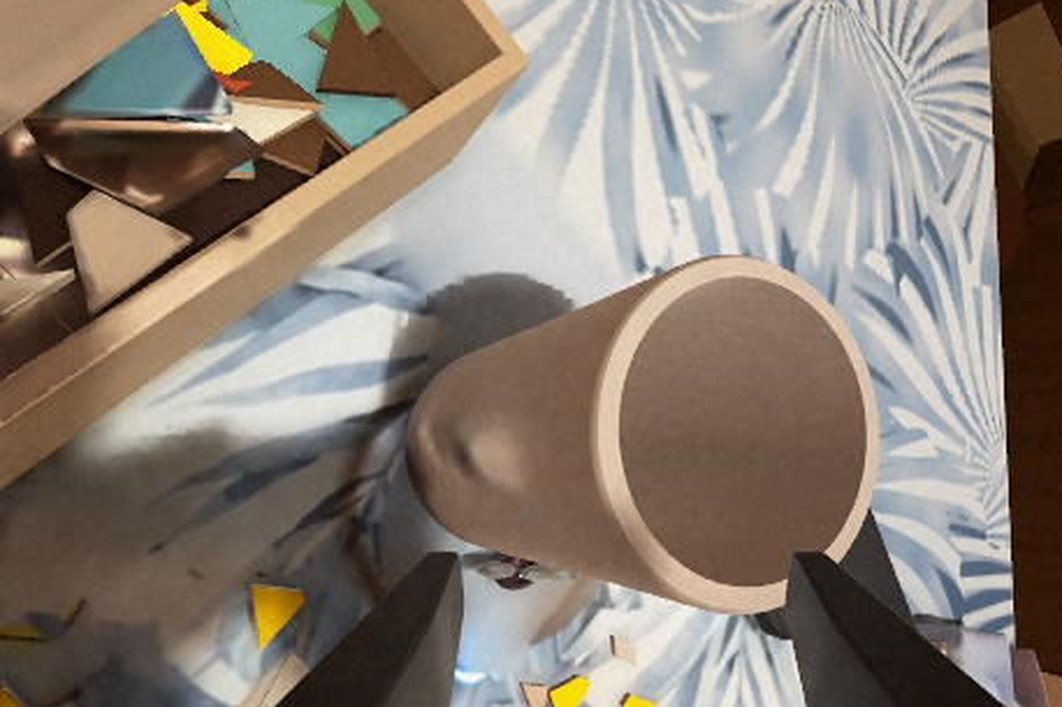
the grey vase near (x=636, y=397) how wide 0.079m
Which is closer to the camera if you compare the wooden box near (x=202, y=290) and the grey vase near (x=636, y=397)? the wooden box
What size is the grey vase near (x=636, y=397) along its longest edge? 0.140m
